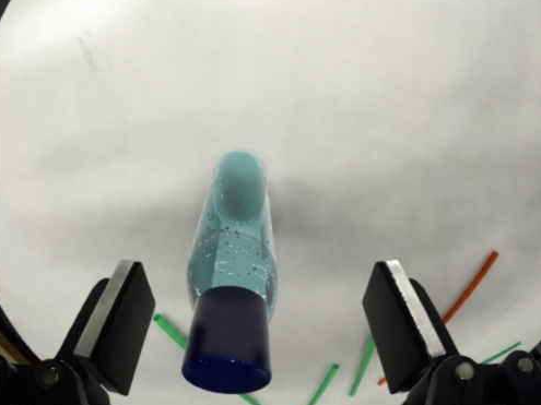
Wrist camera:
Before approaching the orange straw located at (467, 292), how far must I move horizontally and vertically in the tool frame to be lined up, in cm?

right 21.8, then down 13.2

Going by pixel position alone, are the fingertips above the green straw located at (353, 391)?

yes

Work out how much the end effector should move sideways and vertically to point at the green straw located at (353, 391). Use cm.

right 13.5, then down 32.4

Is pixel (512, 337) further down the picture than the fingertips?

yes

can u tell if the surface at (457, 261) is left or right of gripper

right

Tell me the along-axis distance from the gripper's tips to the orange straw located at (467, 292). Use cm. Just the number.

7.3

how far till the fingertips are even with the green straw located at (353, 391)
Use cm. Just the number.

6.7

